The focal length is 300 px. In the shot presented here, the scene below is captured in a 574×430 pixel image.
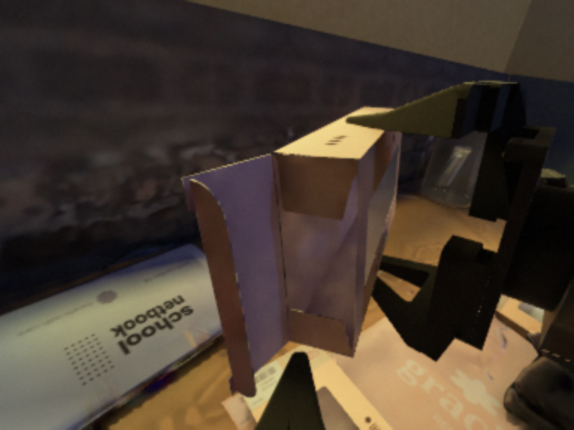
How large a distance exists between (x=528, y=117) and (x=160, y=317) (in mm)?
1600

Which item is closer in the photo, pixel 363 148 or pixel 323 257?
pixel 363 148

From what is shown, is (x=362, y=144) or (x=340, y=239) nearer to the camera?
(x=362, y=144)

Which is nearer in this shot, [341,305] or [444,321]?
[444,321]

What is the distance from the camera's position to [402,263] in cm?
20.5

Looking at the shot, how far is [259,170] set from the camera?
10.8 cm

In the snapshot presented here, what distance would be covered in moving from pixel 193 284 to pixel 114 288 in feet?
0.349

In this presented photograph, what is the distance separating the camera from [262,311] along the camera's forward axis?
12.8cm

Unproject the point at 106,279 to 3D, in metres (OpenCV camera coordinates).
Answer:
(-0.266, 0.098, 0.479)

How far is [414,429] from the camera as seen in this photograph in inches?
13.07

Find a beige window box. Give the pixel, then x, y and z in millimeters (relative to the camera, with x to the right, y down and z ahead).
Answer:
(337, 242), at (38, 21, 217)

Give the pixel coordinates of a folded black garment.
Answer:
(558, 381)

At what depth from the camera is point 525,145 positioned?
0.099m

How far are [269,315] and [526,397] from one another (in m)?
0.406

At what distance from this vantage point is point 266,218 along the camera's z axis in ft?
0.382

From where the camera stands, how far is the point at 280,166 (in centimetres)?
11.2

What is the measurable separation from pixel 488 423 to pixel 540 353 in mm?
122

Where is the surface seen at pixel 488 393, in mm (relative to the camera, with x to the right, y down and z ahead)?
(272, 242, 370)

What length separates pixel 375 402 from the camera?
35.9 cm
